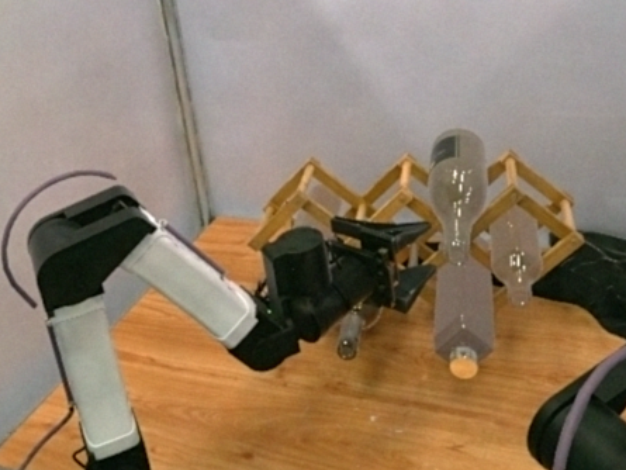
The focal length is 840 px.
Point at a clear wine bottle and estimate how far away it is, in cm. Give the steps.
Position in the image: (456, 163)
Endpoints: (429, 197), (486, 197)
Size in the image = 486 - 429 = 57 px
Real size ≈ 7.8 cm
Distance from the camera = focal length · real size / size in the image = 840 · 7.8 / 57 = 114.9 cm
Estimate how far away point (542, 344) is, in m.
1.212
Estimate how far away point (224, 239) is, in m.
1.638
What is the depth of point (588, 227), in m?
1.426
